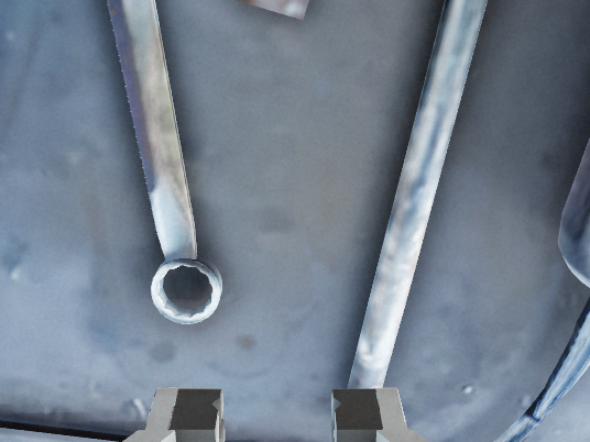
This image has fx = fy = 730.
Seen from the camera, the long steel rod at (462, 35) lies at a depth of 21.2 cm.
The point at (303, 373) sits 27.3 cm from the camera.
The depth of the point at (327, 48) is 22.6 cm.
